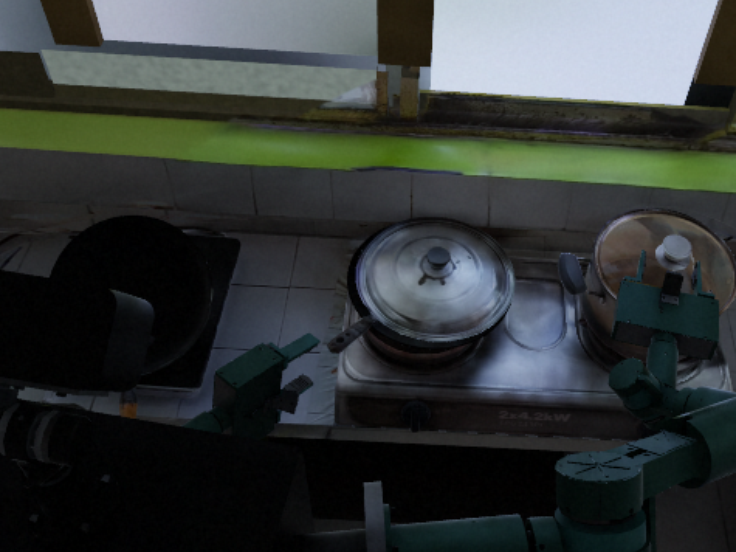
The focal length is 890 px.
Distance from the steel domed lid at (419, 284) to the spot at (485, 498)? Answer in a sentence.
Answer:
They're about 0.61 m apart.
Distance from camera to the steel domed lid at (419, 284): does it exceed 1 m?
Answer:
Yes
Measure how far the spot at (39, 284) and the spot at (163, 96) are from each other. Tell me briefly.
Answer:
Looks like 1.13 m.
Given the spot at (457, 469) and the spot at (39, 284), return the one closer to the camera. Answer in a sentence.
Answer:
The spot at (39, 284) is nearer the lens.
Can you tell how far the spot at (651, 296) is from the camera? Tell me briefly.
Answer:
Close to 1.31 m.
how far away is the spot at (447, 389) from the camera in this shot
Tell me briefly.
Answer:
About 1.55 m from the camera.
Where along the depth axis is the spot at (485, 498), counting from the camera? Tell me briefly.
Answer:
Roughly 1.92 m from the viewpoint.
